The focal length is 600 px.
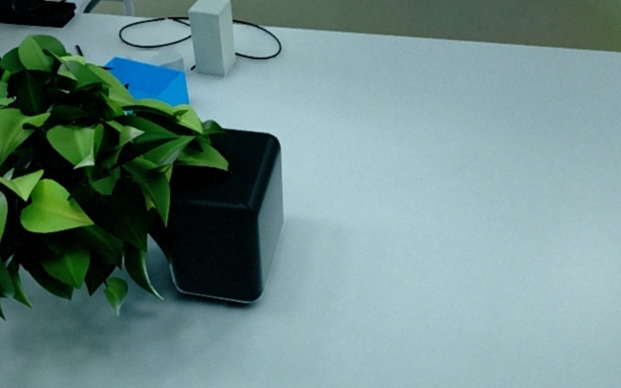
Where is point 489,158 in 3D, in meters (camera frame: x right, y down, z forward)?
(0.285, -0.058, 0.981)

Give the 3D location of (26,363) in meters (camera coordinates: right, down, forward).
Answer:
(-0.337, 0.201, 0.699)

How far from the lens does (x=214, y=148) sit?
72.5 cm

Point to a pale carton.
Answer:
(213, 29)

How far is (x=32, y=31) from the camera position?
51.02 inches

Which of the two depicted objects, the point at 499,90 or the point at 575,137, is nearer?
the point at 575,137

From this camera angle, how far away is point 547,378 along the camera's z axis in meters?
0.699

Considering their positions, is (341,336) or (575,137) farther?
(575,137)

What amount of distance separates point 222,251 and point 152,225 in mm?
92

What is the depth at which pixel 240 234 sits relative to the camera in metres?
0.665

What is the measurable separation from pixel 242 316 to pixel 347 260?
0.540ft

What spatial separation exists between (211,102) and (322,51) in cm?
27.7

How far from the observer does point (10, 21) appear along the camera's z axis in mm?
1317

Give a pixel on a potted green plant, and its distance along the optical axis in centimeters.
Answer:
(37, 188), 56.8 centimeters

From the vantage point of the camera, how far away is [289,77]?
1154mm

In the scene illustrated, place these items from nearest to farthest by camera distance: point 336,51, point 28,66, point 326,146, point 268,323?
point 28,66
point 268,323
point 326,146
point 336,51

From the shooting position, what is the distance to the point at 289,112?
42.18 inches

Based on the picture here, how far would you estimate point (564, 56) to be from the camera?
47.61 inches

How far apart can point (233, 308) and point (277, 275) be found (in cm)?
7.6
